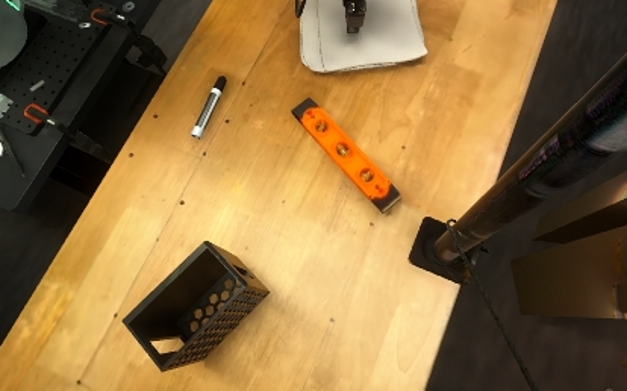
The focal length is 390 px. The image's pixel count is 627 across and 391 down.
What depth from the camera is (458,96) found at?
2.151 feet

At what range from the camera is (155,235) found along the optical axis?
0.633 metres

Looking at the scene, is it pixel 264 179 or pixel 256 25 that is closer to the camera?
pixel 264 179

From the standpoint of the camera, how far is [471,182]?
0.609 m

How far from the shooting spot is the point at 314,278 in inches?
23.19

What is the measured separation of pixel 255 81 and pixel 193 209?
25.2cm

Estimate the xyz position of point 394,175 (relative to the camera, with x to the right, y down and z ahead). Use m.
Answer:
(0.129, -0.033, 0.625)

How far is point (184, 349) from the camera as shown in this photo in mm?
446

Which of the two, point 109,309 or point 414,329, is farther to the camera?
point 109,309

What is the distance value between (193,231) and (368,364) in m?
0.333

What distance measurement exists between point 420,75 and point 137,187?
51.6cm

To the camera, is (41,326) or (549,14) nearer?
(41,326)

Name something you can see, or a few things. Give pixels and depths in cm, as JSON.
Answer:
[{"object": "black box", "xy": [170, 315], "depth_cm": 54.5}]

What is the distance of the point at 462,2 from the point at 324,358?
652 millimetres

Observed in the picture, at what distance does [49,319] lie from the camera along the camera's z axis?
60.9 centimetres

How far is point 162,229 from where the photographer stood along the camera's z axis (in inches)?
24.99

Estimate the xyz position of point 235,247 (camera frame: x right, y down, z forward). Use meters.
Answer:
(-0.121, 0.081, 0.614)

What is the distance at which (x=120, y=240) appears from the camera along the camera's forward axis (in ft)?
2.088
